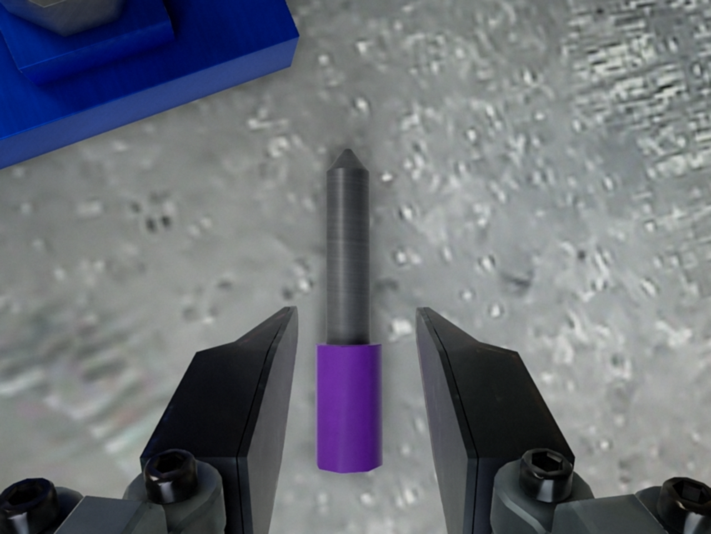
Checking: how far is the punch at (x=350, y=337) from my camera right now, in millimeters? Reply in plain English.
Close to 154 mm.
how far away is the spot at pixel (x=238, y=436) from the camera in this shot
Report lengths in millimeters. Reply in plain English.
Roughly 72 mm.
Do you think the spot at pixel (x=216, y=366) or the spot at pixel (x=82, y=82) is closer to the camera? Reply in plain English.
It's the spot at pixel (x=216, y=366).
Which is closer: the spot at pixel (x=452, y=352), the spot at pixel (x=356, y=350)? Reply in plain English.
the spot at pixel (x=452, y=352)
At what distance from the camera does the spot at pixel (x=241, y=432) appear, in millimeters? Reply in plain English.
It's about 72 mm away.
